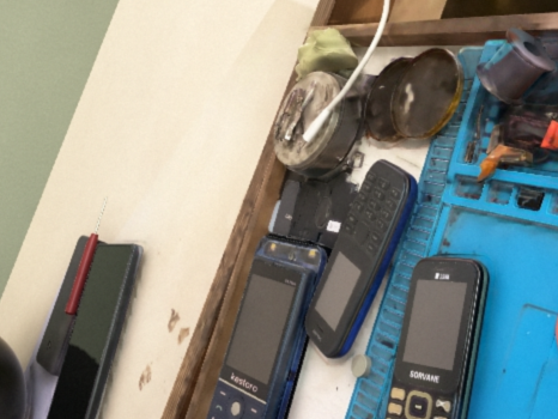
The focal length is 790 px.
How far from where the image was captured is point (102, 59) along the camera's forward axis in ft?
3.19

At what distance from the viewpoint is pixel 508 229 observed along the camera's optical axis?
36.1 cm

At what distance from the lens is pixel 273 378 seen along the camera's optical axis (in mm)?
458

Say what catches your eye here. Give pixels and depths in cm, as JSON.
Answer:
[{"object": "black keypad phone", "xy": [437, 290], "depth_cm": 37.3}, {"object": "black touchscreen slab", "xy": [97, 353], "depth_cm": 66.3}, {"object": "blue keypad phone", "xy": [236, 401], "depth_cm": 47.7}, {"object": "red-handled pick", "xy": [71, 303], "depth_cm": 73.1}]

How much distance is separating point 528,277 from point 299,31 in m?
0.31

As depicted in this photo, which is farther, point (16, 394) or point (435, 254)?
point (16, 394)

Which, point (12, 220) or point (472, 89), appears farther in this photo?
point (12, 220)

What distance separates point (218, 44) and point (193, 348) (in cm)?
28.7

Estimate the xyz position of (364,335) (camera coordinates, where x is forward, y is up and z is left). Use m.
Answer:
(0.428, -0.068, -0.046)

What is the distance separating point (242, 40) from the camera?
66.4cm

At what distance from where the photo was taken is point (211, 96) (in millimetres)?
678

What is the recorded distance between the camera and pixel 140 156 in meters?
0.77

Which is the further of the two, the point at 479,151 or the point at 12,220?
the point at 12,220

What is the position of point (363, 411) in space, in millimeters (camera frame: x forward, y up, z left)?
(409, -103, -43)

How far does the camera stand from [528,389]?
32.9 cm

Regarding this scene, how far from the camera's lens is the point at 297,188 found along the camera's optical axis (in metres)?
0.51

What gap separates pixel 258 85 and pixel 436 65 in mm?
213

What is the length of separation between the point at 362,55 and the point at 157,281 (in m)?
0.26
